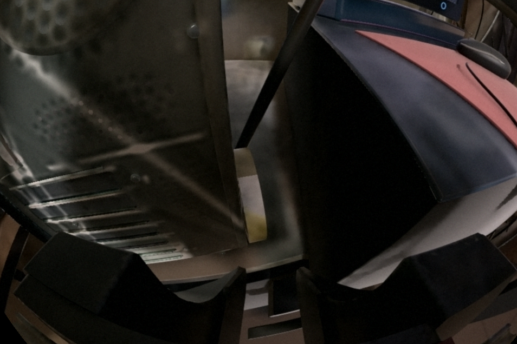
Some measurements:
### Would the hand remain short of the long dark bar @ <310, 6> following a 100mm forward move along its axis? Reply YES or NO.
NO

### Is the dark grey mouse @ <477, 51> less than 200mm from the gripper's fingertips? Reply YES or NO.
NO

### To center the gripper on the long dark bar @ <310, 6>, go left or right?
right

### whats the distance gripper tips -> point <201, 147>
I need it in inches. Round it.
3

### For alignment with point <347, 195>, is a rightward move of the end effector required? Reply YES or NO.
YES

